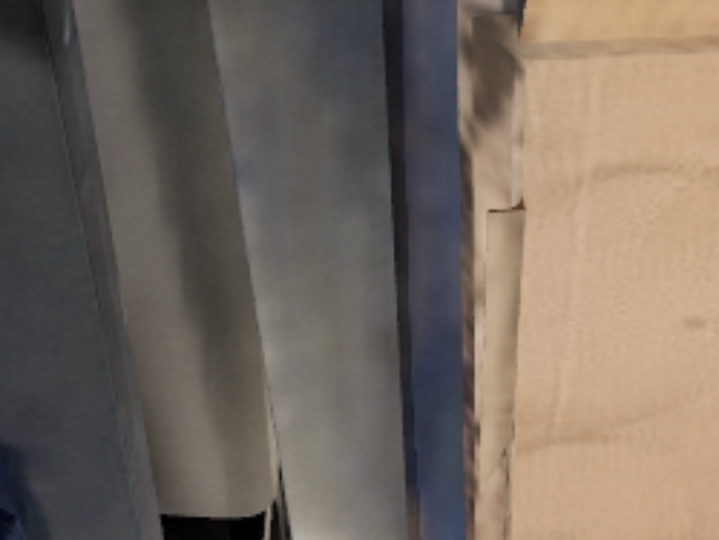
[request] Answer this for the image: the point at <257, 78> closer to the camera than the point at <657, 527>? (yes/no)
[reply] yes
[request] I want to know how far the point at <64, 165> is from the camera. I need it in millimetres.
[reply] 265
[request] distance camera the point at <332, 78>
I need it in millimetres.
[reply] 221
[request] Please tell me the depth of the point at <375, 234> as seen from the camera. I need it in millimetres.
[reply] 247
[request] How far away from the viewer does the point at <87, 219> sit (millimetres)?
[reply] 281
